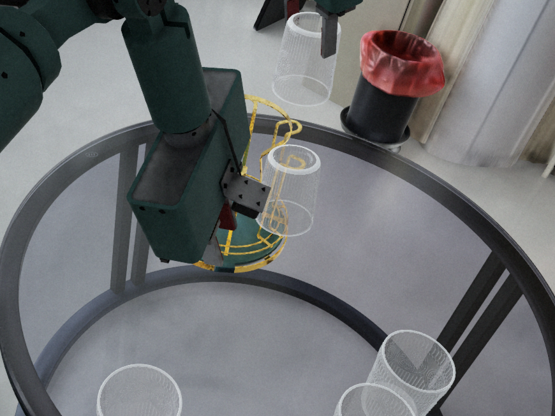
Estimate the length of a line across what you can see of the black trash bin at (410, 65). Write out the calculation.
Physical size: about 22.0 cm
Edge pixels: (358, 80), (432, 94)
Size in pixels = sqrt((432 - 358)^2 + (94 - 80)^2) = 75 px
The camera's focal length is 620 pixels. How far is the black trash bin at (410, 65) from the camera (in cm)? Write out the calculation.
Depth = focal length * physical size / size in pixels = 620 * 22.0 / 75 = 181.9 cm
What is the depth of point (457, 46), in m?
1.772
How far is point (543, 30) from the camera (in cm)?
166.8
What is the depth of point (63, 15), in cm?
37.0
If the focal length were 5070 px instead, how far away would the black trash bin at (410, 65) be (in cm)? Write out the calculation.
Depth = focal length * physical size / size in pixels = 5070 * 22.0 / 75 = 1487.2 cm
